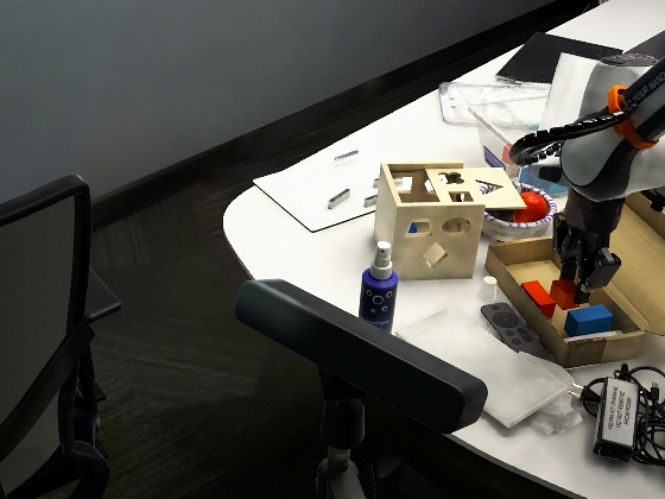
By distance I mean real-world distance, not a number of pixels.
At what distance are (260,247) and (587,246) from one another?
537 millimetres

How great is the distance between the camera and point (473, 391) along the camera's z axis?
515 mm

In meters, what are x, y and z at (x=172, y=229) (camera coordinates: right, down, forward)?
(-0.532, -0.065, 2.894)

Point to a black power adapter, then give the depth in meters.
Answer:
[614, 414], 1.137 meters

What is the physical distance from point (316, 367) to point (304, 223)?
0.923 metres

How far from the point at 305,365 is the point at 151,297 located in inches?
21.21

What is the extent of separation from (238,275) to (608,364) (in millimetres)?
1591

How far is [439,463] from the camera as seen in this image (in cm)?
212.1

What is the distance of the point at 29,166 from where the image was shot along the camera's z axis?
2.604 m

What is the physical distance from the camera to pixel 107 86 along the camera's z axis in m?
2.703

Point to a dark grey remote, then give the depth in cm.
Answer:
(506, 324), 132.2 cm

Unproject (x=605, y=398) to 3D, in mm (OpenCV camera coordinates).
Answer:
(355, 194, 1155)

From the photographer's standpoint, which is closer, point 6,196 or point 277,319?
point 277,319

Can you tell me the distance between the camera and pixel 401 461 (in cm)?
211.9

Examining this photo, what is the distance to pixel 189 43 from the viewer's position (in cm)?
288.8

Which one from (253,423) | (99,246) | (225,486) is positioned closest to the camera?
(225,486)

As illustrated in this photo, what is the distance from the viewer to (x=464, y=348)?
1.267 meters

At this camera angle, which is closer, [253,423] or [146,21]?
[253,423]

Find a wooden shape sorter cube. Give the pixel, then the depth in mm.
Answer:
(429, 254), 1469 mm

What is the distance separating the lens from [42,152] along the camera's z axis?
103.12 inches
